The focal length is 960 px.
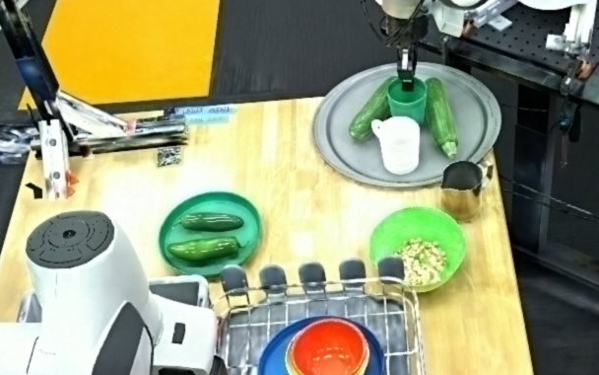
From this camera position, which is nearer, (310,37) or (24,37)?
(24,37)

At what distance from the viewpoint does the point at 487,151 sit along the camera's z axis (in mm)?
1742

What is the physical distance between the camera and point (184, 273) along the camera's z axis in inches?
64.65

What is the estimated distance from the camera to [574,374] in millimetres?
2276

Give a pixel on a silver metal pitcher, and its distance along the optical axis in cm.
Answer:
(454, 190), 160.3 cm

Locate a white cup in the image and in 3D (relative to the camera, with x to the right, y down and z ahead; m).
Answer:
(397, 131), at (0.180, -0.102, 1.752)

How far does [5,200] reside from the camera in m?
2.883

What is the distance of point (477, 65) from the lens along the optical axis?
1877 millimetres

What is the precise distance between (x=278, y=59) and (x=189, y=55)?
30.7cm

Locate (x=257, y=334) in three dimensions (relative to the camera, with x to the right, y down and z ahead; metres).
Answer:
(-0.066, 0.233, 1.543)

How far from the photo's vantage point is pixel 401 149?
5.540 ft

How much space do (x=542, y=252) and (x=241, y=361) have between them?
114.5 cm

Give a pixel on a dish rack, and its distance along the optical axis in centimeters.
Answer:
[314,272], 148.8 centimeters

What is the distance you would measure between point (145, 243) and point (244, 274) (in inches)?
11.68

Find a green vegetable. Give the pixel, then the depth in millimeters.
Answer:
[223,247], 1652 millimeters

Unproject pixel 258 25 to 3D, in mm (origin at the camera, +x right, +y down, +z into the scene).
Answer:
(-140, -555, 3261)

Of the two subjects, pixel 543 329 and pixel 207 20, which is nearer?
pixel 543 329

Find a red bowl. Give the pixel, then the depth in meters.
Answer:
(322, 363), 1.418 meters

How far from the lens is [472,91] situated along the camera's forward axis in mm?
1855

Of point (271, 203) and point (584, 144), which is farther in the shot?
point (584, 144)

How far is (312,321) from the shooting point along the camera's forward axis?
1466 millimetres

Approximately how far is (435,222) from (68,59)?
2008mm
